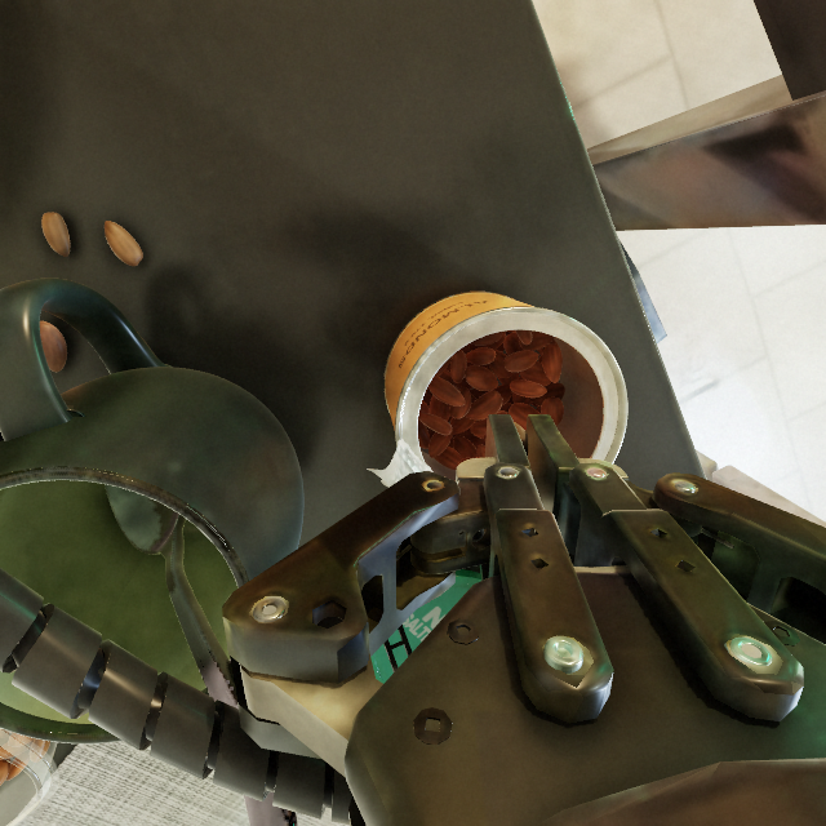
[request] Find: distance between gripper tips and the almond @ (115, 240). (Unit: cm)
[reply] 17.2 centimeters.
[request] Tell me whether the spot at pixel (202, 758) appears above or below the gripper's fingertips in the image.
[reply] Below.
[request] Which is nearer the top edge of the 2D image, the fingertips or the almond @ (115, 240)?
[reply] The almond @ (115, 240).
